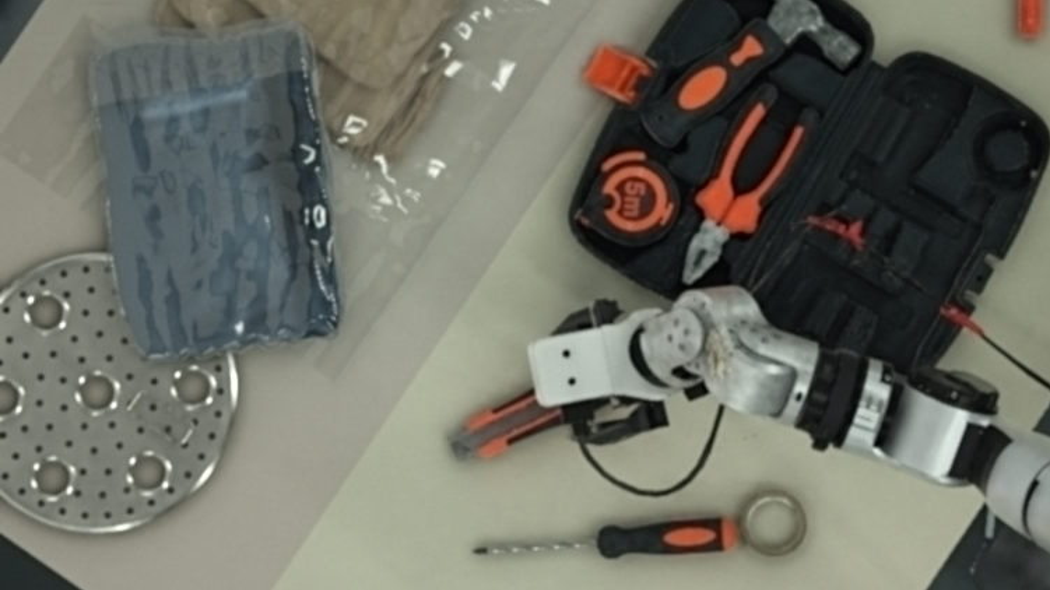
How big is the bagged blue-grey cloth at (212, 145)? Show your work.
Actual size ≈ 23.2 cm
Opposite edges: (200, 29), (234, 351)
Apparent size = √((234 - 200)² + (351 - 29)²) = 324 px
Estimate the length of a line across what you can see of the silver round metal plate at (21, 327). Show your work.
Actual size ≈ 15.8 cm
Opposite edges: (19, 393), (239, 393)
Apparent size = 239 - 19 = 220 px
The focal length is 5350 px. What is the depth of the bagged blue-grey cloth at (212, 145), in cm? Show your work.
Depth = focal length · actual size / apparent size = 5350 · 23.2 / 324 = 383.1 cm
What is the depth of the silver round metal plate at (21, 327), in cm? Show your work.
Depth = focal length · actual size / apparent size = 5350 · 15.8 / 220 = 384.2 cm
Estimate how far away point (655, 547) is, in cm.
379.8
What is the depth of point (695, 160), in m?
3.81
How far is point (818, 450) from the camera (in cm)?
364.9
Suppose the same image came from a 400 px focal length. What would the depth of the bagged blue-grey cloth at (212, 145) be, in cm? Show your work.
Depth = focal length · actual size / apparent size = 400 · 23.2 / 324 = 28.6 cm
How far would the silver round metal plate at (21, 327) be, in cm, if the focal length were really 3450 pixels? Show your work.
Depth = focal length · actual size / apparent size = 3450 · 15.8 / 220 = 247.8 cm
